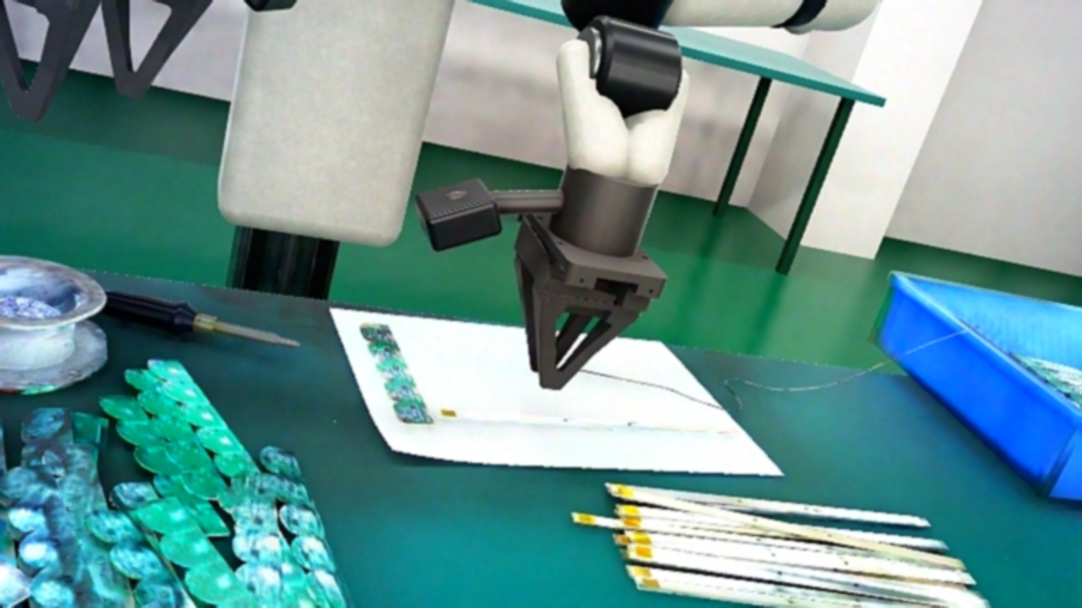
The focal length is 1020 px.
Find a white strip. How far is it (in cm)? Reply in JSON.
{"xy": [745, 518], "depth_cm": 63.1}
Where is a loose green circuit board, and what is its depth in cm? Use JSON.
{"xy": [289, 563], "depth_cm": 48.7}
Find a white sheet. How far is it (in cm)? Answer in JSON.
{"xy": [495, 353], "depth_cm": 77.0}
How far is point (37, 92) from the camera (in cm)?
51.6
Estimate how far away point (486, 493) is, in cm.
59.7
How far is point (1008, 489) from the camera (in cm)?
80.7
